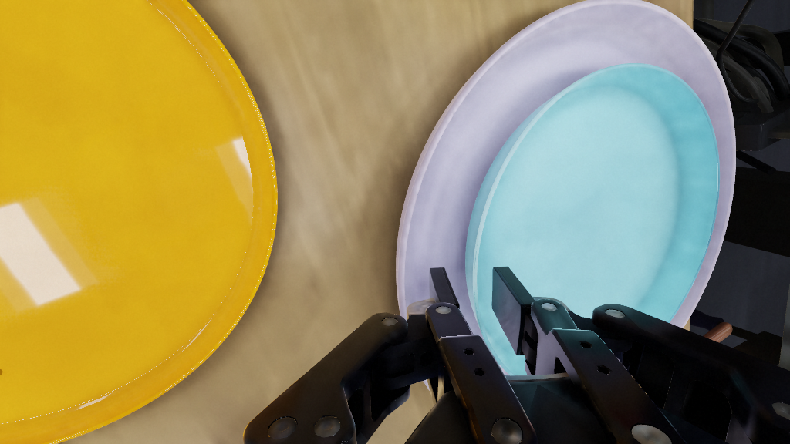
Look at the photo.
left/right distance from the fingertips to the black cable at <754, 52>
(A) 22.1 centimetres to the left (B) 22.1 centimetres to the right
B
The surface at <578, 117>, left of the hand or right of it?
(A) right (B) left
A
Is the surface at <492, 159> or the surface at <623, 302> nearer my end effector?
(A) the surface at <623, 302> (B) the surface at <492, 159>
B
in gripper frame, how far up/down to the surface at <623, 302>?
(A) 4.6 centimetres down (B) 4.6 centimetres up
A
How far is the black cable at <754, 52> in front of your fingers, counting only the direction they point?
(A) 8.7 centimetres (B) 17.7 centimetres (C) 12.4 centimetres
C
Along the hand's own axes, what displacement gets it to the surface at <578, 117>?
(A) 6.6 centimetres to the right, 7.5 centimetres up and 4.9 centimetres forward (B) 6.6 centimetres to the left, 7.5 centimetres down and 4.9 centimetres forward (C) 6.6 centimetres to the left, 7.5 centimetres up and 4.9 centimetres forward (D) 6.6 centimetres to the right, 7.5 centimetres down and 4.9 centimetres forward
A
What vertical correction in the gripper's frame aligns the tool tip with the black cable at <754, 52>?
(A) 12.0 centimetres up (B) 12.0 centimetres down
A
